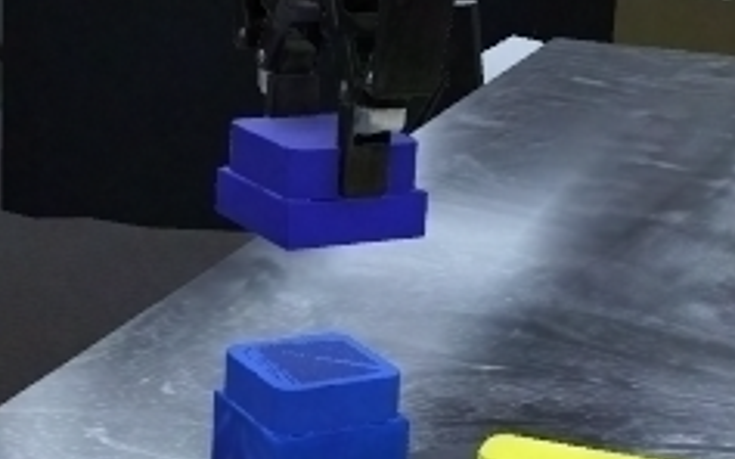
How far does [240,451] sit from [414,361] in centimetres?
20.2

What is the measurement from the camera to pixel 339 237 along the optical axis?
737 millimetres

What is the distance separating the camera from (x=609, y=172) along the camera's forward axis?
1423 millimetres

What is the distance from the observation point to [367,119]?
716 millimetres

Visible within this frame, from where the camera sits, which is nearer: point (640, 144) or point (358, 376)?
point (358, 376)

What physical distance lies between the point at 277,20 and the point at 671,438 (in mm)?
299

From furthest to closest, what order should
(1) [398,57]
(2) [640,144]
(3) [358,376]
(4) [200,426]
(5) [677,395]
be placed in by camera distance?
1. (2) [640,144]
2. (5) [677,395]
3. (4) [200,426]
4. (3) [358,376]
5. (1) [398,57]

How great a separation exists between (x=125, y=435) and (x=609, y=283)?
38.0 cm

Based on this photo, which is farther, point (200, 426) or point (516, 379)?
point (516, 379)

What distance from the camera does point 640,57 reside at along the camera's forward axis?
1.92m

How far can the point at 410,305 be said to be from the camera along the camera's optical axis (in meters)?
1.08

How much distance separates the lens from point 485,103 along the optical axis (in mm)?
1643

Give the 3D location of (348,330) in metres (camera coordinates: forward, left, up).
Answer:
(1.035, 0.010, -0.055)

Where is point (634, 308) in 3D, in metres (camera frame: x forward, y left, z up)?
(1.099, -0.157, -0.047)

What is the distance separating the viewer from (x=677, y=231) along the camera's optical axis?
50.00 inches

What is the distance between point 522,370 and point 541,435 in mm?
91

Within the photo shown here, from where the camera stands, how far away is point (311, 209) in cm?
72.7

